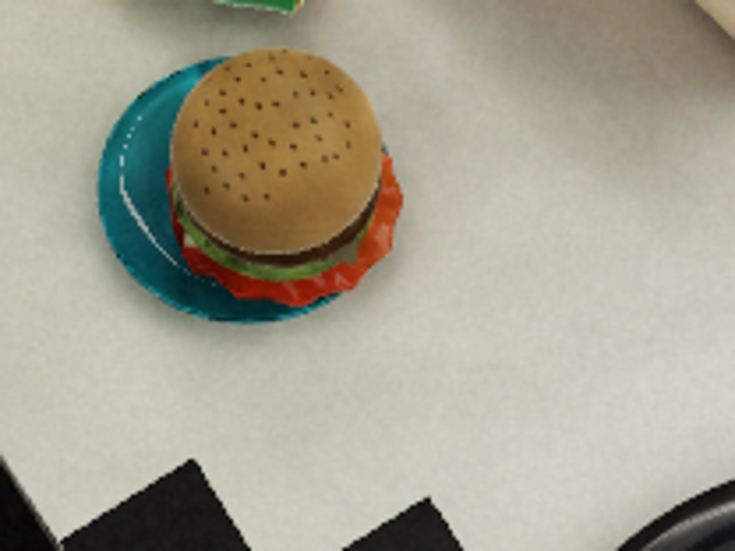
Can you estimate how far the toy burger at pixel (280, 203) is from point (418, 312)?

8.0 centimetres

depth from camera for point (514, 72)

68.8 centimetres

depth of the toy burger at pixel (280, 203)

59.4 centimetres

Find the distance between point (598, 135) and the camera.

68.1 centimetres

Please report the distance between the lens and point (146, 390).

63.5 centimetres

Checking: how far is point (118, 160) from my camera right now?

66.1 centimetres

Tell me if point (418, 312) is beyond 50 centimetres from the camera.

yes

